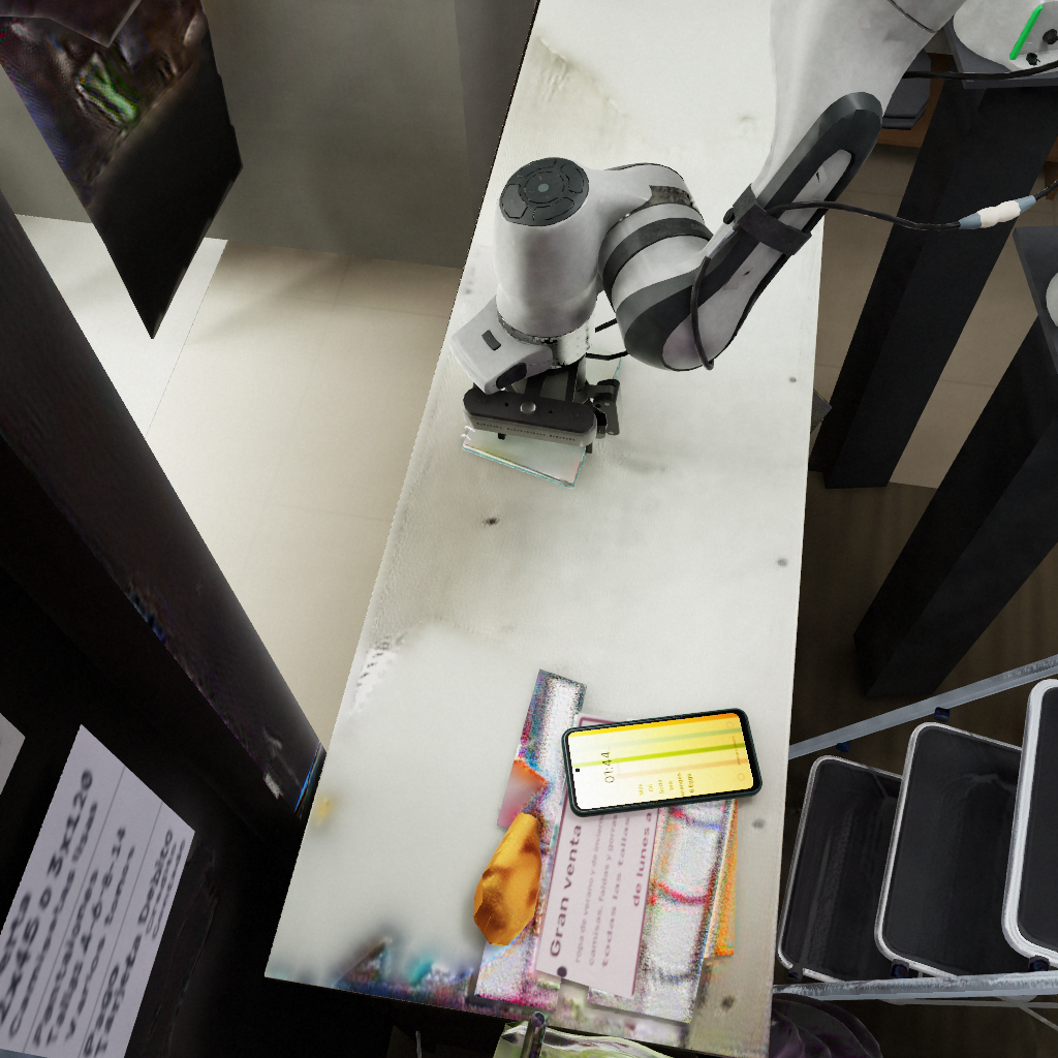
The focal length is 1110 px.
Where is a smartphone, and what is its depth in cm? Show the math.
Pixel: (689, 766)
Endpoints: (565, 774), (755, 750)
Size in the image = √((755 − 565)² + (774 − 750)²) = 192 px
Actual size ≈ 17.1 cm
Depth = focal length × actual size ÷ size in the image = 1110 × 17.1 ÷ 192 = 98.9 cm
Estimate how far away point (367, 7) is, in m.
2.33
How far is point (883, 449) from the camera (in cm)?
226.5
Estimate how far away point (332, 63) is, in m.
2.47
